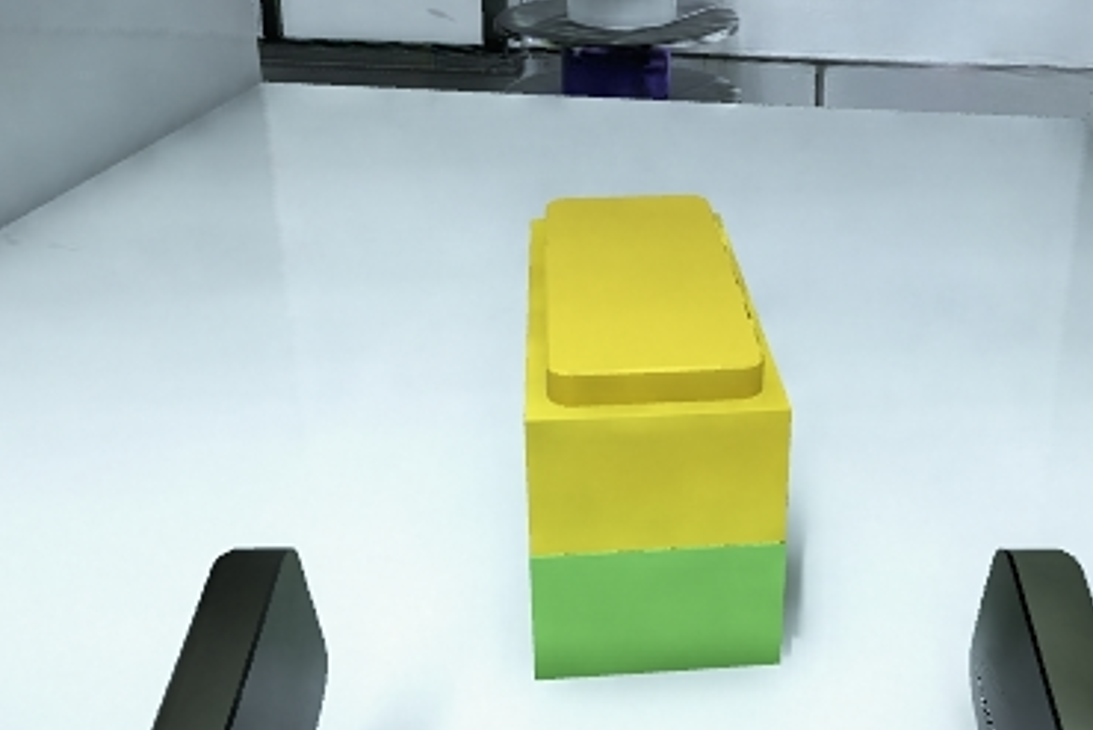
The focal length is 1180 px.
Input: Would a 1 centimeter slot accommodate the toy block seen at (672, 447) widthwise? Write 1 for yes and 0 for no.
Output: 0
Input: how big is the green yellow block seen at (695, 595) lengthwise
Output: My estimate is 3.2 centimeters.
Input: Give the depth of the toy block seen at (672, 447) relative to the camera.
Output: Roughly 14.1 centimeters.
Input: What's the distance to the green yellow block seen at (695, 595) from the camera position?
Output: 14.9 centimeters or so.
